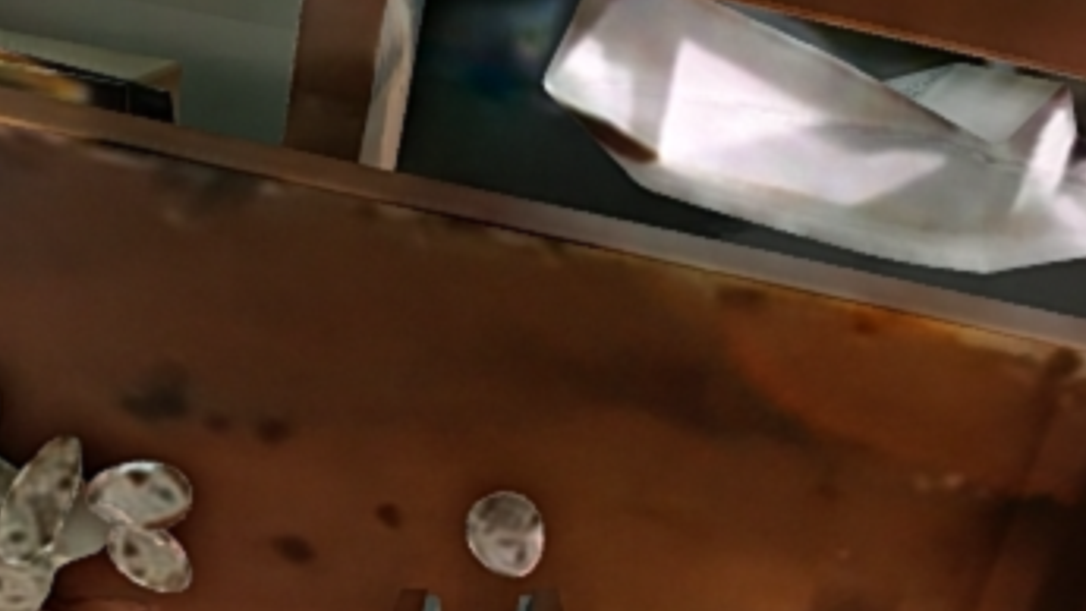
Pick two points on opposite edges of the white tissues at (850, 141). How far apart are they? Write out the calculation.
True size ≈ 4.2 cm
Edge pixels: (826, 242), (866, 76)
Apparent size = √((866 − 826)² + (242 − 76)²) = 171 px
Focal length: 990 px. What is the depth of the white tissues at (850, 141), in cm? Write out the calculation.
Distance from the camera = focal length × true size / apparent size = 990 × 4.2 / 171 = 24.3 cm
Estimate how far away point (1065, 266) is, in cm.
31.7
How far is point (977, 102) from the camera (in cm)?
27.1
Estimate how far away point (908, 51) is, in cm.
29.6
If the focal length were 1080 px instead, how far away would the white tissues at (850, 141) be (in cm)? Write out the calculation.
Distance from the camera = focal length × true size / apparent size = 1080 × 4.2 / 171 = 26.5 cm
